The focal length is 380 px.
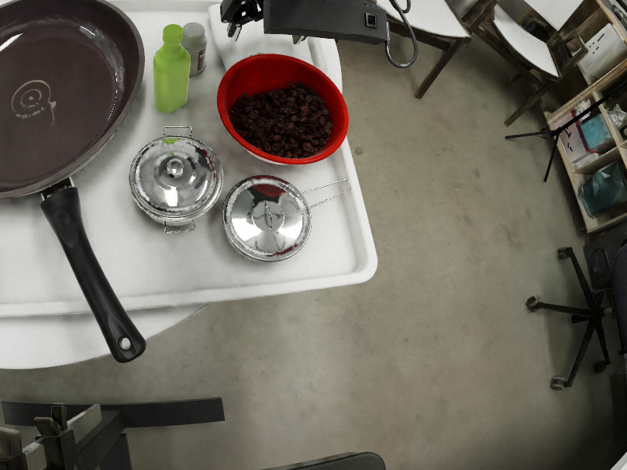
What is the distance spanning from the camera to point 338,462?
0.621ft

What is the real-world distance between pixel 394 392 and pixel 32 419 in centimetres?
109.5

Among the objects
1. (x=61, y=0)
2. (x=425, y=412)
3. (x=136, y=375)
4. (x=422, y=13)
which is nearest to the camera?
(x=61, y=0)

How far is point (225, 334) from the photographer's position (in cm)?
108.1

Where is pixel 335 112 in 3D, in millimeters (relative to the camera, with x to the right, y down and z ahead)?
(28, -154, 470)

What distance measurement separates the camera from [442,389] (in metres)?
1.26

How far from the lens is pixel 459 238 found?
149.9 centimetres

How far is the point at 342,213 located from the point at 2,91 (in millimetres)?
479

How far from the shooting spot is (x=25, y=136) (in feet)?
1.17

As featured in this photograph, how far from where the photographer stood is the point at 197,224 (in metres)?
0.41

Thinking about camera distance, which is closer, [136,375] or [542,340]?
[136,375]

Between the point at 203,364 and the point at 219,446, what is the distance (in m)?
0.25

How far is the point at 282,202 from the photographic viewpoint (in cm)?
42.1

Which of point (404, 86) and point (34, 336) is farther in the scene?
point (404, 86)

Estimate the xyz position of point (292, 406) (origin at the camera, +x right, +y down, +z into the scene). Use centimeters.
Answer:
(-6.2, 51.5, 108.0)

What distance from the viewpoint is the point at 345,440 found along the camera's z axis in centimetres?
109.5

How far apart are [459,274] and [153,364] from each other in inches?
45.11
